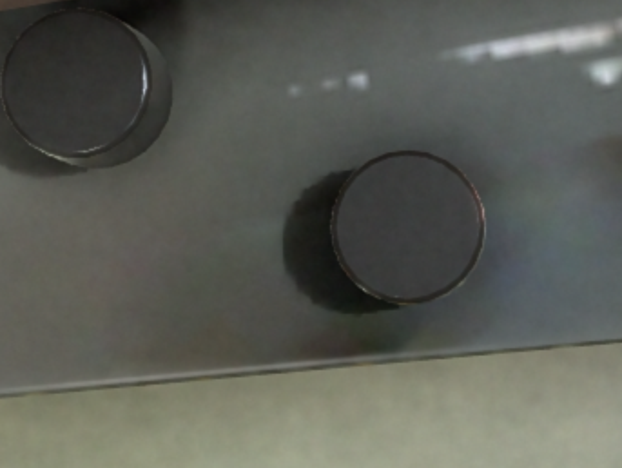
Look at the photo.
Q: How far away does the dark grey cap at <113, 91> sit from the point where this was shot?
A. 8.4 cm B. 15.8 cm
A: B
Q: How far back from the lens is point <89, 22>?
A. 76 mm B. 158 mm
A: B
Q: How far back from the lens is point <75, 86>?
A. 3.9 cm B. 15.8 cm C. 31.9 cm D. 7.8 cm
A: B
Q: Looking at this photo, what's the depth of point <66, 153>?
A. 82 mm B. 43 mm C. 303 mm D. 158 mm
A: D
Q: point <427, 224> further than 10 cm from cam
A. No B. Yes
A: B
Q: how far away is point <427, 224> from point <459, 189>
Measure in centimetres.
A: 0.5 cm
